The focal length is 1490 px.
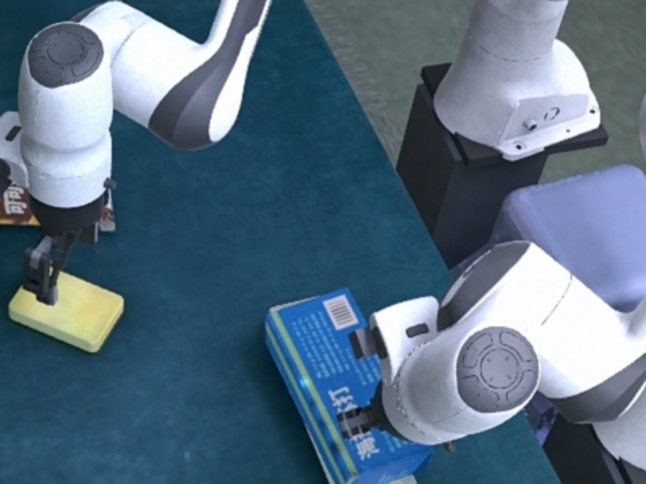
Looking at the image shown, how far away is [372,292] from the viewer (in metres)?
1.763

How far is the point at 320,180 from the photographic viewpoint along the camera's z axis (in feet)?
6.111

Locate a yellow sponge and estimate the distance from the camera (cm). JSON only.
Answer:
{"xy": [80, 319], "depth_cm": 164.9}

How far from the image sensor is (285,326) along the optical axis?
5.294ft

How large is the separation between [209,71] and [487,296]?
0.357 m

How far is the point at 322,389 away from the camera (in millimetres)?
1568

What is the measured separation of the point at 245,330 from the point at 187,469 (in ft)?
0.642

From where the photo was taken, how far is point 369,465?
151.7 centimetres

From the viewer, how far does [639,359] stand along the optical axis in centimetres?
124.9

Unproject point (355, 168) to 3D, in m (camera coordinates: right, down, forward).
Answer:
(0.042, -0.093, 1.884)

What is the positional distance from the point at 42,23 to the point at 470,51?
0.568 meters

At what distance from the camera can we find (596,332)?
1.255 m

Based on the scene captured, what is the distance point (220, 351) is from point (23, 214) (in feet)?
0.936

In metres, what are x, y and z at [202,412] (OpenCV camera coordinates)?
(-0.132, 0.186, 1.628)

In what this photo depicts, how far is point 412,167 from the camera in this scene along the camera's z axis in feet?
6.777

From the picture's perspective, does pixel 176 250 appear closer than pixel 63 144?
No

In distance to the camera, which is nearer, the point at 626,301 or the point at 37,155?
the point at 37,155

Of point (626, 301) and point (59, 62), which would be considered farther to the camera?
point (626, 301)
